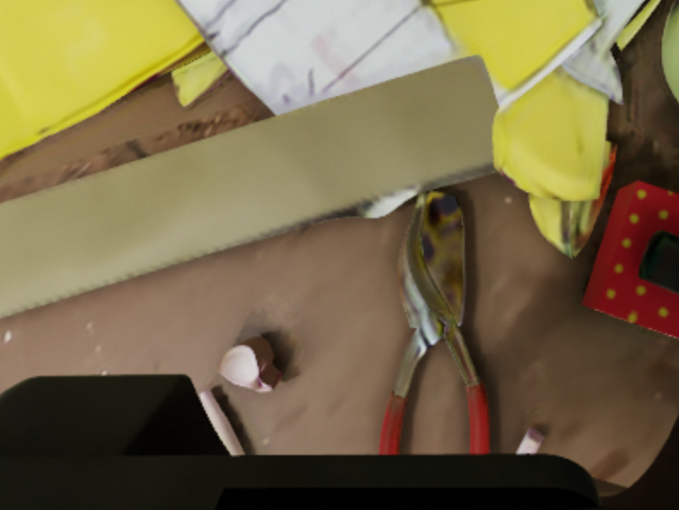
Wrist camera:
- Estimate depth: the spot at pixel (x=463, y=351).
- Looking through the camera, the spot at pixel (x=463, y=351) is about 21.0 centimetres away.
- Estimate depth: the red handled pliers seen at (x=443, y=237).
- Looking through the camera, the red handled pliers seen at (x=443, y=237) is about 21.5 centimetres away.
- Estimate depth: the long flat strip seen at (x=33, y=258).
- Looking through the camera, the long flat strip seen at (x=33, y=258) is about 25.4 centimetres away.
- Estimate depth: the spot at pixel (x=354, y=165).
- Looking through the camera, the spot at pixel (x=354, y=165) is about 22.2 centimetres away.
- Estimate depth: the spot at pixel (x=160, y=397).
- Looking through the camera, the spot at pixel (x=160, y=397) is about 5.4 centimetres away.
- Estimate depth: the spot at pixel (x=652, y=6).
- Looking through the camera, the spot at pixel (x=652, y=6) is about 19.1 centimetres away.
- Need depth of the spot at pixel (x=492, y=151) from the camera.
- The distance from the camera to the spot at pixel (x=492, y=151) is 20.8 centimetres.
